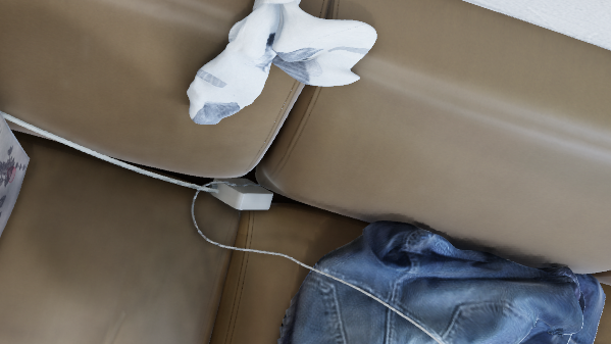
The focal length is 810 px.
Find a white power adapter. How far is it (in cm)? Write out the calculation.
Position in the image: (253, 199)
Edge pixels: (213, 195), (272, 199)
Size in pixels = √((272 − 213)² + (199 − 195)²) = 59 px
True size ≈ 9.3 cm
Depth = focal length × true size ÷ size in pixels = 810 × 9.3 ÷ 59 = 127.7 cm
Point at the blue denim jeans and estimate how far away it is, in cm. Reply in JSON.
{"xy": [471, 284], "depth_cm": 118.5}
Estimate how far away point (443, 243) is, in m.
1.182
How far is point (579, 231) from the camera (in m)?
1.141
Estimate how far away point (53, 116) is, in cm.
101.4
